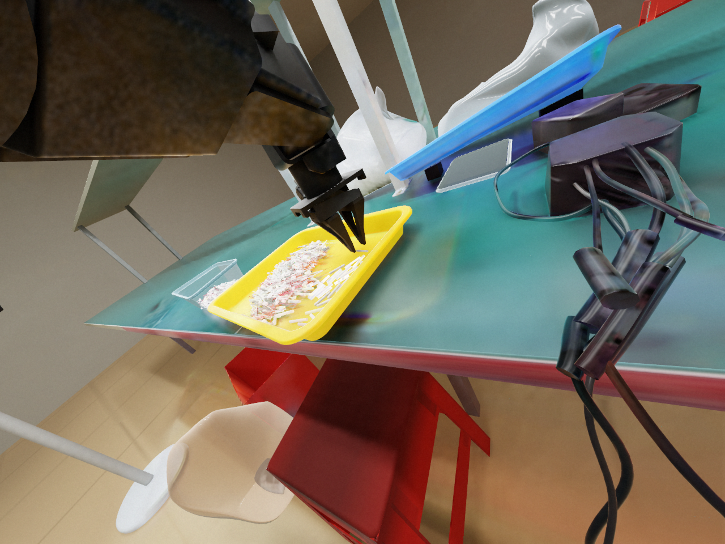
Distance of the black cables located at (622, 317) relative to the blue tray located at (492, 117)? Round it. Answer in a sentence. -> Between the blue tray located at (492, 117) and the black cables located at (622, 317), the distance is 0.34 m.
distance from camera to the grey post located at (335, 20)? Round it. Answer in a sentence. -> The z-distance from the camera to the grey post located at (335, 20) is 0.40 m.
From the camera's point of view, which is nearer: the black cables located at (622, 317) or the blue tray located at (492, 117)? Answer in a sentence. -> In the comparison between the black cables located at (622, 317) and the blue tray located at (492, 117), the closer to the camera is the black cables.
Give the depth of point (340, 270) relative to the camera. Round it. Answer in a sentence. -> The picture puts point (340, 270) at a depth of 0.36 m.
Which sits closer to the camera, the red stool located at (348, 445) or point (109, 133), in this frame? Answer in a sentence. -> Of point (109, 133) and the red stool located at (348, 445), the one nearer the lens is point (109, 133).
